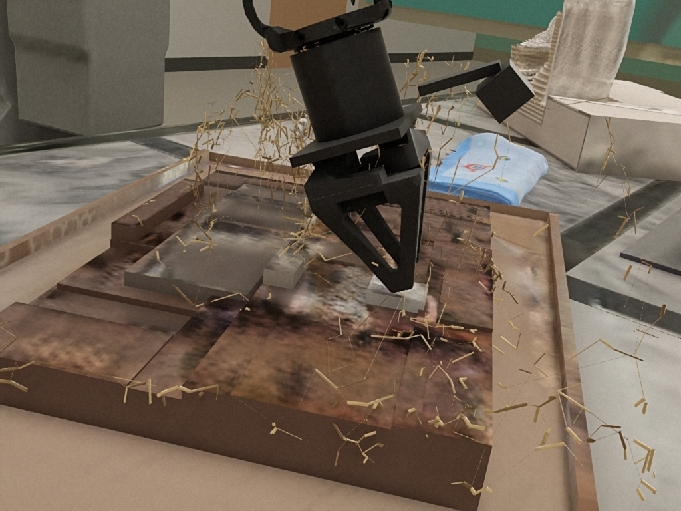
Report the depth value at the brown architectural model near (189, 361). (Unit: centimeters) Roughly 38.3 centimeters
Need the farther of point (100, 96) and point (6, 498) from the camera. Point (100, 96)
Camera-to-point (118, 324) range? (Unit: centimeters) Roughly 40.9 centimeters
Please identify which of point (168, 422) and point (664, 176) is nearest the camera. Point (168, 422)
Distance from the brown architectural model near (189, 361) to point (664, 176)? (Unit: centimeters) Roughly 95.3 centimeters
